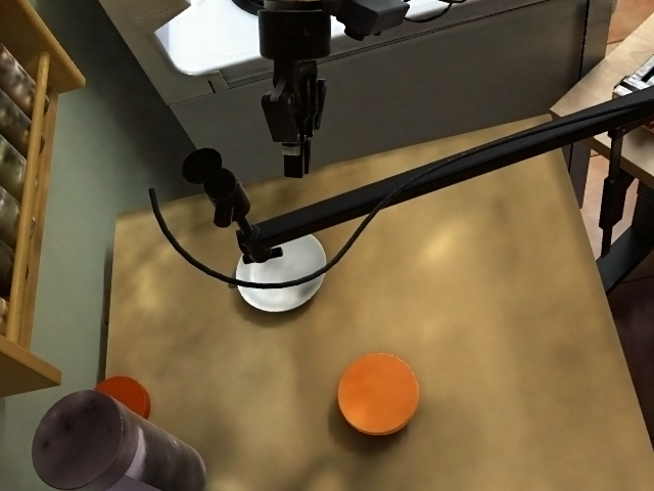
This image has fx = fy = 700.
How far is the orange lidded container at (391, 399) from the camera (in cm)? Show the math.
Real size ≈ 7.8 cm
Edge pixels: (378, 353), (378, 434)
Size in the image = 434 - 353 = 81 px
Distance = focal length × real size / size in the image = 700 × 7.8 / 81 = 67.4 cm
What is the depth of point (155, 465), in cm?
59.0
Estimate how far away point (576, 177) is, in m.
1.296
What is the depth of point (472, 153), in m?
0.517
